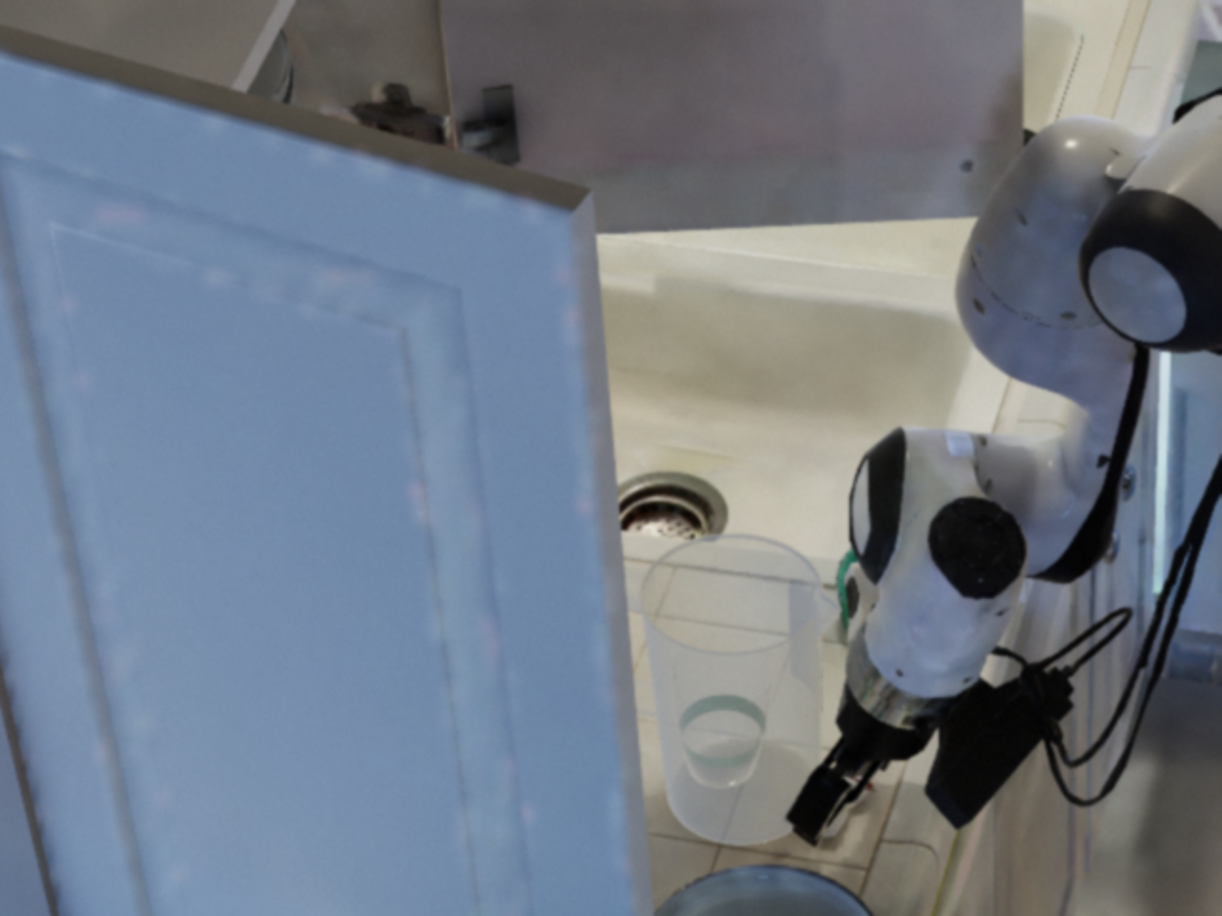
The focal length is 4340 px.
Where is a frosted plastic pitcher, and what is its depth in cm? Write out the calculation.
Pixel: (734, 715)
Edges: (728, 534), (754, 843)
Size in the image = √((754 − 728)² + (843 − 534)²) = 310 px
True size ≈ 23.0 cm
Depth = focal length × true size / size in the image = 4340 × 23.0 / 310 = 322.0 cm
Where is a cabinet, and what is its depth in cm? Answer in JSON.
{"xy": [278, 761], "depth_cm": 220.3}
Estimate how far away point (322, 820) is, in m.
2.219
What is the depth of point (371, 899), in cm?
224.5
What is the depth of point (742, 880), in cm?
307.2
